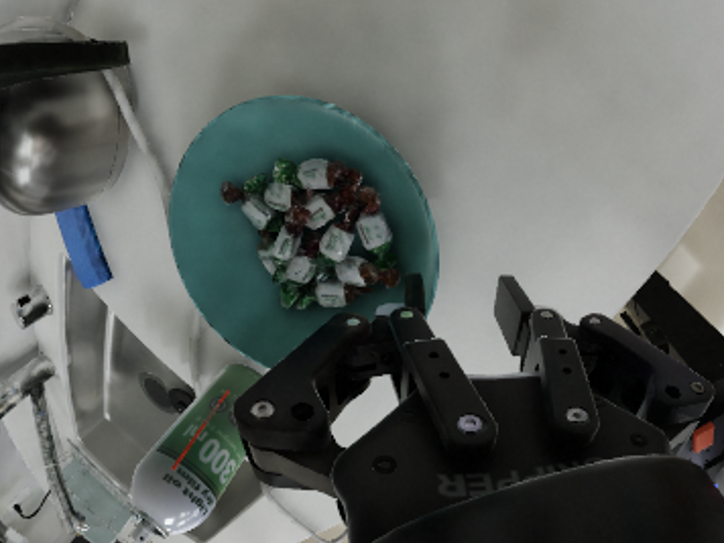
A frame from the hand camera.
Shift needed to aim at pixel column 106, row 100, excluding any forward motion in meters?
Left 0.270 m / up 0.118 m
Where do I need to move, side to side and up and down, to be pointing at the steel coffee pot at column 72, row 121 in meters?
Left 0.277 m / up 0.104 m
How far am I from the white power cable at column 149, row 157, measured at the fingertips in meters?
Roughly 0.266 m
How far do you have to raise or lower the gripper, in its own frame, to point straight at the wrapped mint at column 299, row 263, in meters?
Down 0.015 m
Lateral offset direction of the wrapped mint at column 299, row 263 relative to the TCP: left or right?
Left
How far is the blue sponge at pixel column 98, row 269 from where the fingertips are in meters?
Roughly 0.381 m
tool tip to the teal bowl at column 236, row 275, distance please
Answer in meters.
Roughly 0.170 m
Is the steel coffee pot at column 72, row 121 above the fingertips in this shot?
Yes
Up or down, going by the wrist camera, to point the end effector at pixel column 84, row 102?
Up
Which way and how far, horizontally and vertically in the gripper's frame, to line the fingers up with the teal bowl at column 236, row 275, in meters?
Left 0.150 m / down 0.026 m
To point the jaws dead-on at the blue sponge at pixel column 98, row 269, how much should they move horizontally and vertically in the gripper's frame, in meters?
Left 0.359 m / down 0.047 m
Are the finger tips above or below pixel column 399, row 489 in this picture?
Above
